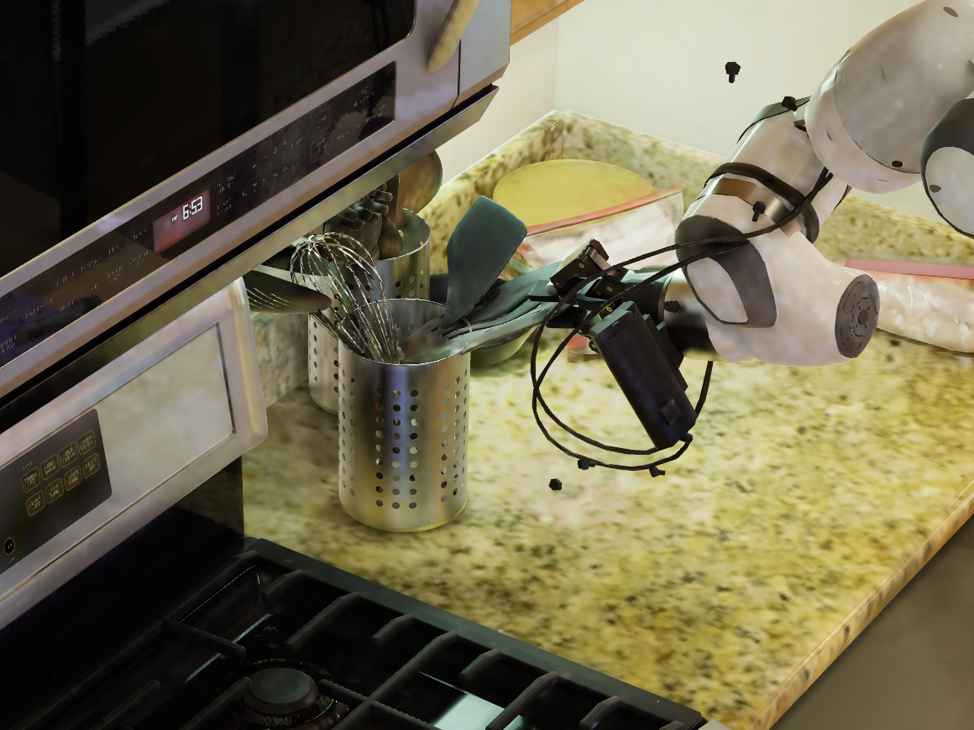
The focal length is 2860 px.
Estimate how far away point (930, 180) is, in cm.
194.6
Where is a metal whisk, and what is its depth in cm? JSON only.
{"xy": [312, 242], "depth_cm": 255.7}
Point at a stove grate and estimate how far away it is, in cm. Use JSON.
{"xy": [667, 714], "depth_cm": 238.9}
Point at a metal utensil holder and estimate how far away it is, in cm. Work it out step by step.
Pixel: (433, 381)
Edge pixels: (339, 433), (468, 433)
Size in pixels = 468 - 339 = 129 px
Physical size ~ 11.9 cm
Depth = focal length * physical size / size in pixels = 2860 * 11.9 / 129 = 263.8 cm
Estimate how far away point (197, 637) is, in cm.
245.4
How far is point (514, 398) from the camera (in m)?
2.849
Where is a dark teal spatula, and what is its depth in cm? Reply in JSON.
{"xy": [470, 254], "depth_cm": 263.7}
